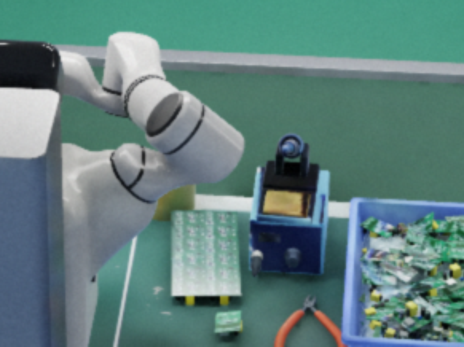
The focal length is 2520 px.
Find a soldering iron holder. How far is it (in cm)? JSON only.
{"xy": [286, 174], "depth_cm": 373.5}
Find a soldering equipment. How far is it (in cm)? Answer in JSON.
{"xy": [276, 207], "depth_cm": 366.2}
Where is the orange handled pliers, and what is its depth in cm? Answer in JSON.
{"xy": [329, 325], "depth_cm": 356.7}
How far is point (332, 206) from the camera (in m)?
3.853
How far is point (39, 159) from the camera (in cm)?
289.3
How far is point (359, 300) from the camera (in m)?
3.569
